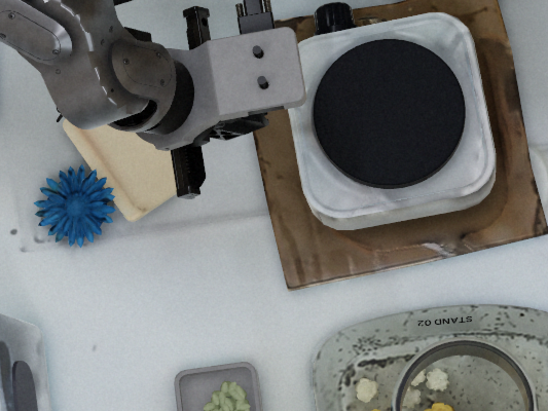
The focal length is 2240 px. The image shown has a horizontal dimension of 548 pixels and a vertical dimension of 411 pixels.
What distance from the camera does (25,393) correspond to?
1.517 meters

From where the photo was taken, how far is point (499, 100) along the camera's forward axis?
1.594 meters

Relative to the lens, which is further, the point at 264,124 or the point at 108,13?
the point at 264,124

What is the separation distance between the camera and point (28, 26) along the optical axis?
4.333ft

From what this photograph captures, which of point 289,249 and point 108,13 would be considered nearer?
point 108,13

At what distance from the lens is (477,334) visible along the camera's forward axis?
1.541 meters

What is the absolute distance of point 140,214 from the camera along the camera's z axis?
5.210ft

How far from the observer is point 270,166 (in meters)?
1.593

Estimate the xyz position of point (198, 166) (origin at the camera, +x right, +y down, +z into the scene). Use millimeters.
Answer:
(-48, -25, 1446)

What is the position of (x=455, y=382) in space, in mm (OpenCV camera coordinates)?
(125, 121, 1534)

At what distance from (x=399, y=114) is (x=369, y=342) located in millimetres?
159

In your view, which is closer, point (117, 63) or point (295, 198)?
point (117, 63)

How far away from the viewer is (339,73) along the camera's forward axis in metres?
1.545

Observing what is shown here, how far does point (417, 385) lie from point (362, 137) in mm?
175

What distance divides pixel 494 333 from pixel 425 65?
191 millimetres

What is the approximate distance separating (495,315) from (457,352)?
0.188 metres

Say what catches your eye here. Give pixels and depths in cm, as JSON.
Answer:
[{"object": "cream flower", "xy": [368, 390], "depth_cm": 153.1}, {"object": "blue flower", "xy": [71, 211], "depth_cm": 158.6}, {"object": "grey tray", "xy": [204, 383], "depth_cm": 156.2}, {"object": "white hot plate", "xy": [422, 120], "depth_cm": 153.4}]

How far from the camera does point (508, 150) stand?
1.585m
